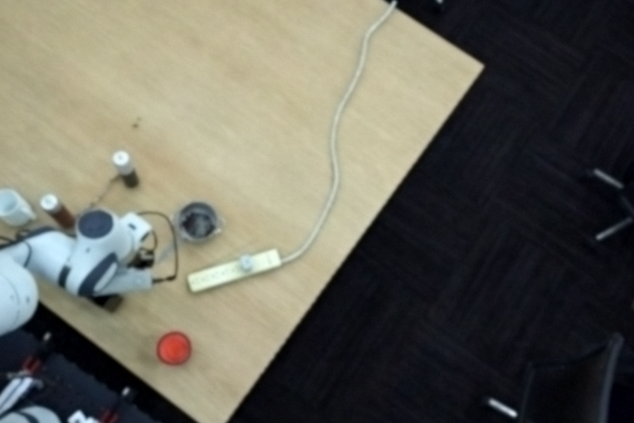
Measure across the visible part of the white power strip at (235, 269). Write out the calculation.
Actual size ~ 26.6 cm
Endpoints: (189, 284), (278, 257)
Size in the image = sqrt((278 - 189)**2 + (284 - 257)**2) = 93 px
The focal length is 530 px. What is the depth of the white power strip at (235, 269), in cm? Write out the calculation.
Depth = focal length * actual size / size in the image = 530 * 26.6 / 93 = 151.6 cm
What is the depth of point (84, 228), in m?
1.042
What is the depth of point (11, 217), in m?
1.461
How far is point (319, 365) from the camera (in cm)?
223.5
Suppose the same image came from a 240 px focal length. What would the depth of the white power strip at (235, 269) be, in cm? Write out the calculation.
Depth = focal length * actual size / size in the image = 240 * 26.6 / 93 = 68.6 cm
